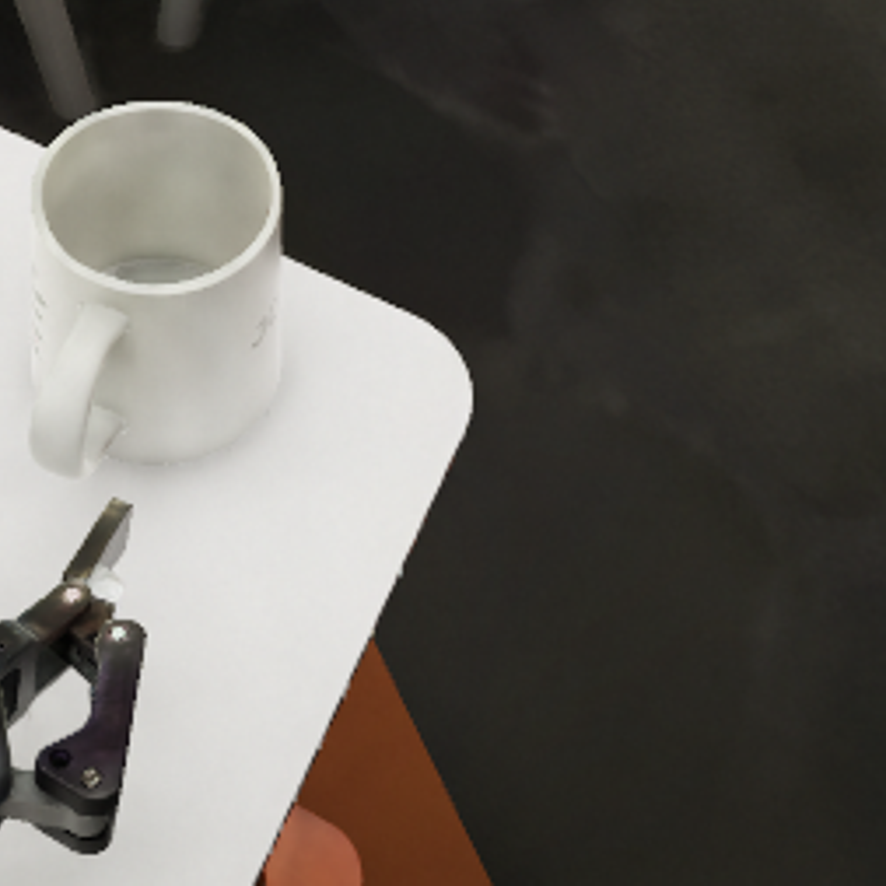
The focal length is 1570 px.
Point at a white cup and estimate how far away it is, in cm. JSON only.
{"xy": [120, 313], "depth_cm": 53.1}
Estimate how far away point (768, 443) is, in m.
1.37
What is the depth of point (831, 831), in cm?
116.1
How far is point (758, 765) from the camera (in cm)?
118.9
